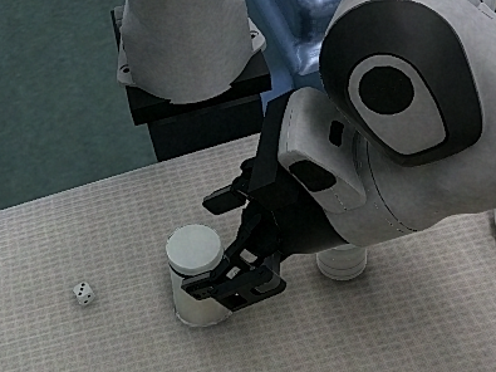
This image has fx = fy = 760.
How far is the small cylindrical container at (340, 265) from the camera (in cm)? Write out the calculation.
Physical size ≈ 4.5 cm
Opposite edges: (318, 267), (366, 263)
Size in pixels = √((366 - 318)² + (267 - 263)²) = 48 px
Distance from the camera = focal length · physical size / size in pixels = 760 · 4.5 / 48 = 71.2 cm
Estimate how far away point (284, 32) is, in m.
1.05
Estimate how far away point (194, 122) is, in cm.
92.7
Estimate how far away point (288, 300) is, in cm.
74.0
